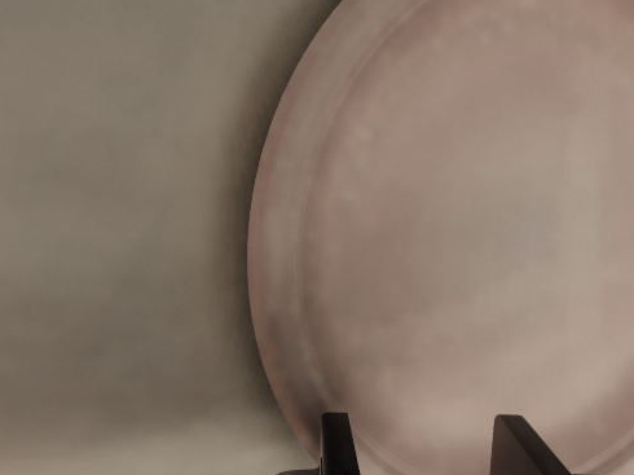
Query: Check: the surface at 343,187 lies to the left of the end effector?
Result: Yes
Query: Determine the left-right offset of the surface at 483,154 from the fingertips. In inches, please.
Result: I'd say 0.8 inches to the right.
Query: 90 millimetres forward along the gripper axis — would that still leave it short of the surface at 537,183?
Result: No
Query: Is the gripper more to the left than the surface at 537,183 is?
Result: Yes
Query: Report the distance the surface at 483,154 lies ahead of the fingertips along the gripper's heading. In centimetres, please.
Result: 3.3 centimetres from the fingertips.
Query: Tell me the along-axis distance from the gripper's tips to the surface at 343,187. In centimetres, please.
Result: 1.7 centimetres from the fingertips.
